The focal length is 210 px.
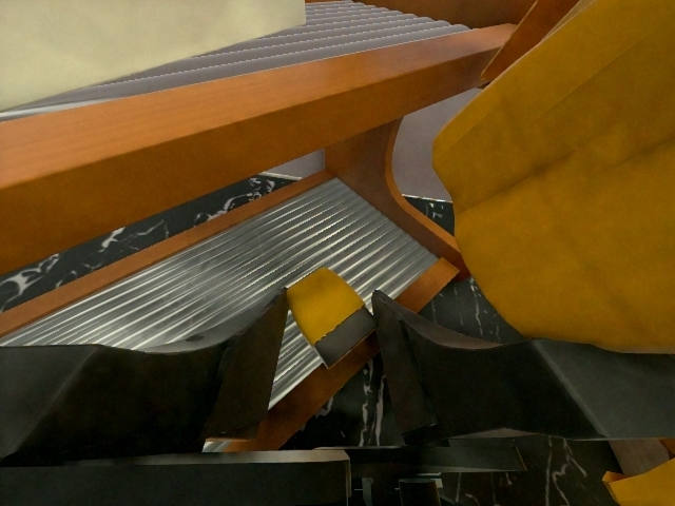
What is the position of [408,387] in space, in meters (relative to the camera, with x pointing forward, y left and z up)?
(0.083, -0.029, -0.054)

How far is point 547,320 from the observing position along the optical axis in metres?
0.032

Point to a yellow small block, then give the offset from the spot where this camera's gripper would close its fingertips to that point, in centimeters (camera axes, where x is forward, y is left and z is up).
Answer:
(341, 312), offset (-1.0, -0.7, -1.4)

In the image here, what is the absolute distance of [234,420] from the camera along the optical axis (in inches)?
2.76

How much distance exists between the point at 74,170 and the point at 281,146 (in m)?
0.027

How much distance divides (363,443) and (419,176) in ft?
0.854

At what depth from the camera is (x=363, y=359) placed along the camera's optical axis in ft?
0.439

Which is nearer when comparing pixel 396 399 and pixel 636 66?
pixel 636 66

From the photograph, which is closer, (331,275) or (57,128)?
(57,128)

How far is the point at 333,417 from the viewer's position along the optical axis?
0.135 meters

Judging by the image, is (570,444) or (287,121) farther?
(570,444)

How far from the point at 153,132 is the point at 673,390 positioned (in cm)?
8.1

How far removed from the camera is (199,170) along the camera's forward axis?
0.033 m

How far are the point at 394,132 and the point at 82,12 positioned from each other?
161 mm

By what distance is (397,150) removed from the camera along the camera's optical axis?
23.3 centimetres

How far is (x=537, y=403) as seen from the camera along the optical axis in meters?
0.033

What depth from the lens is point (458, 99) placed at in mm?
187

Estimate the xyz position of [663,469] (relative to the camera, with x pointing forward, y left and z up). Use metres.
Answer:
(0.026, -0.042, -0.028)
